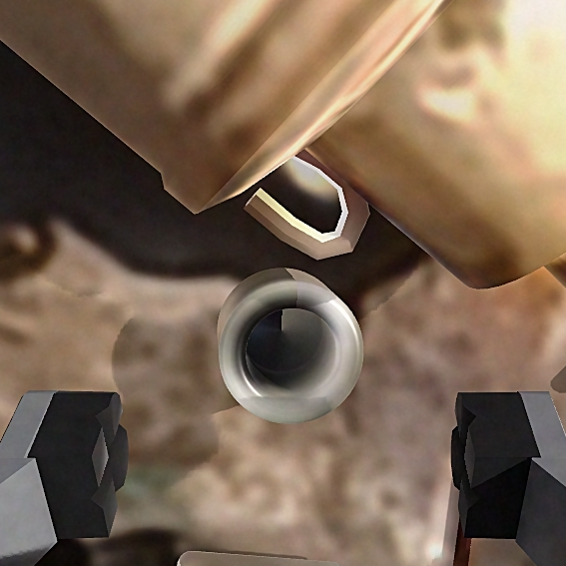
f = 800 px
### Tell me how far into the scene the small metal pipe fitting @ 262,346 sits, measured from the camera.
About 0.19 m

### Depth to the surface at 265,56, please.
About 0.09 m

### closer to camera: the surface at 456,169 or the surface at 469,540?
The surface at 456,169

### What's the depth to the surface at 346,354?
About 0.16 m

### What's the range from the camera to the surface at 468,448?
About 0.12 m

